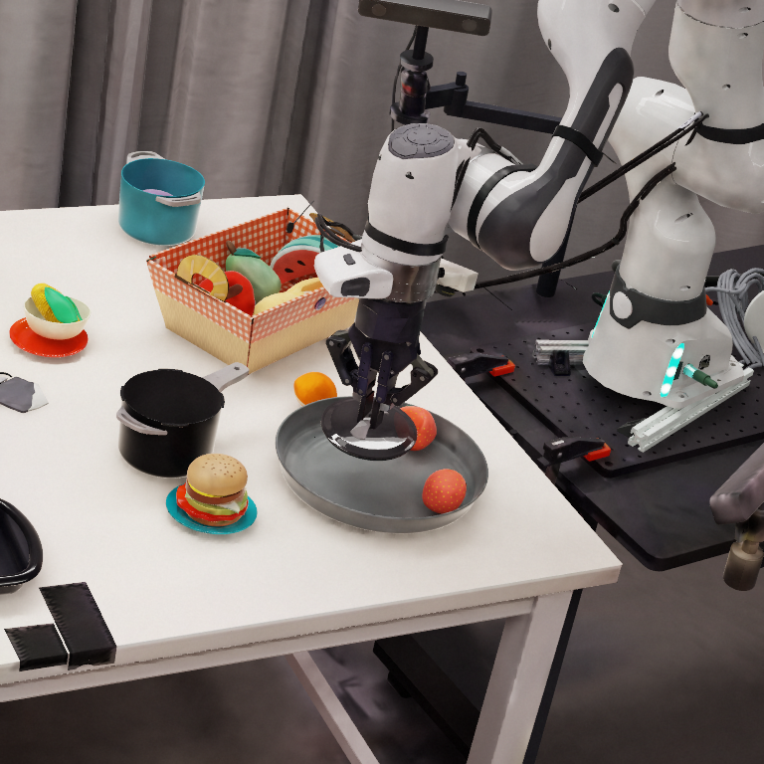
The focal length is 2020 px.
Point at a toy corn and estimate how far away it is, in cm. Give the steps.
Location: (67, 311)
Edge pixels: (43, 317), (64, 296)
Apparent size = sqrt((64 - 43)^2 + (317 - 296)^2) = 30 px
Physical size ≈ 3.7 cm
Distance from the camera = focal length * physical size / apparent size = 2020 * 3.7 / 30 = 249.1 cm
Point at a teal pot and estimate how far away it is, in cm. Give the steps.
Location: (156, 226)
Edge pixels: (120, 192), (199, 207)
Apparent size = sqrt((199 - 120)^2 + (207 - 192)^2) = 80 px
Physical size ≈ 10.8 cm
Distance from the camera = focal length * physical size / apparent size = 2020 * 10.8 / 80 = 272.7 cm
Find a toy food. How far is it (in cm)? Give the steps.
Location: (226, 477)
Edge pixels: (187, 474), (247, 474)
Apparent size = 247 - 187 = 60 px
Physical size ≈ 6.6 cm
Distance from the camera = focal length * physical size / apparent size = 2020 * 6.6 / 60 = 222.2 cm
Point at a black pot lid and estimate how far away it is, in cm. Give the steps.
Location: (392, 440)
Edge pixels: (321, 420), (416, 440)
Apparent size = sqrt((416 - 321)^2 + (440 - 420)^2) = 97 px
Physical size ≈ 11.0 cm
Distance from the camera = focal length * physical size / apparent size = 2020 * 11.0 / 97 = 229.1 cm
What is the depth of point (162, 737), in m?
3.04
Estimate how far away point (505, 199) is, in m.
2.11
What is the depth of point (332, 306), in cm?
255.8
